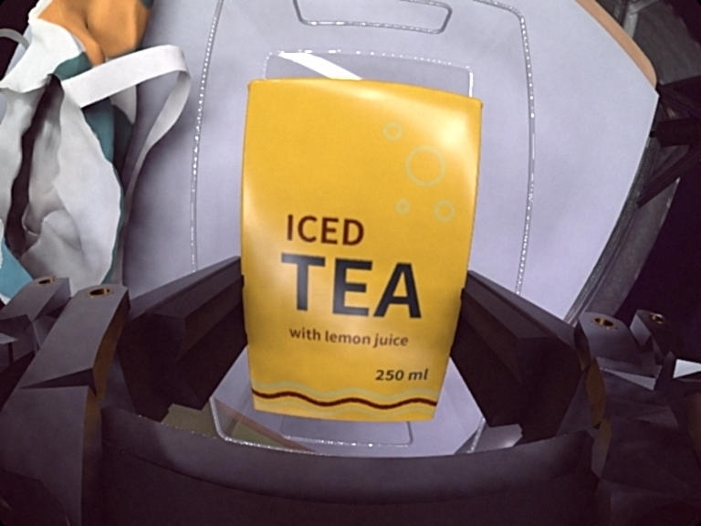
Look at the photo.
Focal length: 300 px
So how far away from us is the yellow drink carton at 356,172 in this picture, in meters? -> About 0.072 meters.
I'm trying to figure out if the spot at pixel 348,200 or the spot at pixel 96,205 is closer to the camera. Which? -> The spot at pixel 348,200.
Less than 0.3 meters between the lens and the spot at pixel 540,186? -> Yes.
